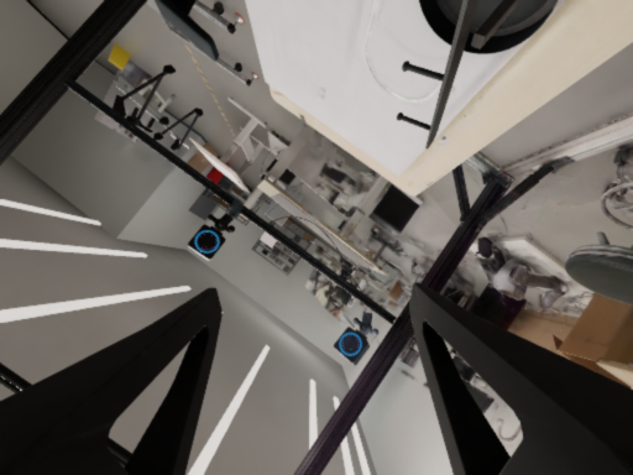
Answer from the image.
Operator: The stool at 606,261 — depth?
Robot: 91.3 centimetres
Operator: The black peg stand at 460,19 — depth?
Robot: 18.6 centimetres
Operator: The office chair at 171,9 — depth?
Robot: 78.6 centimetres
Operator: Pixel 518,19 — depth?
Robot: 33.8 centimetres
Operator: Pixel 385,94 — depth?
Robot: 59.8 centimetres
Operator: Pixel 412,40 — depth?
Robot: 45.2 centimetres
